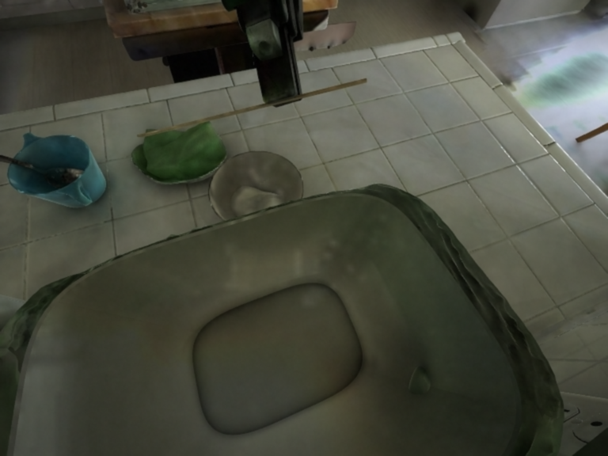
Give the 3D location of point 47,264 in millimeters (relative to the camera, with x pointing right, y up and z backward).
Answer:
(-347, -50, -363)

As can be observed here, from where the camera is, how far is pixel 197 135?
416mm

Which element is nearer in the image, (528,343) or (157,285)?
(528,343)

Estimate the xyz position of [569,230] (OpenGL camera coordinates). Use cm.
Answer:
(42.8, -0.4, -43.4)

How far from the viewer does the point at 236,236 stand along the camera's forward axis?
192 millimetres

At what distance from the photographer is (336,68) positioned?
56.4 centimetres

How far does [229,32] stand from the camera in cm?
73.5

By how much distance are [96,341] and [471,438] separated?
0.756ft

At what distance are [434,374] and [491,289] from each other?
0.075 meters

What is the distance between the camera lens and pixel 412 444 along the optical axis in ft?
0.511

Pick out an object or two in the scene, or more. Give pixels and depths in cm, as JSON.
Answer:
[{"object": "thin wooden stick", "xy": [161, 130], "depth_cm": 19.7}, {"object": "metal utensil", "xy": [64, 176], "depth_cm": 40.0}]

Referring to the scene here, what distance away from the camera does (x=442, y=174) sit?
0.466 metres

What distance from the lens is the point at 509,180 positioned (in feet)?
1.540

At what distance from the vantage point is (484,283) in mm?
165

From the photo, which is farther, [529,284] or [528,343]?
[529,284]

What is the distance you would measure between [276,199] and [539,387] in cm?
32.7

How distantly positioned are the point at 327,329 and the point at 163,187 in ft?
1.072

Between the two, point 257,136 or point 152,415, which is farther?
point 257,136
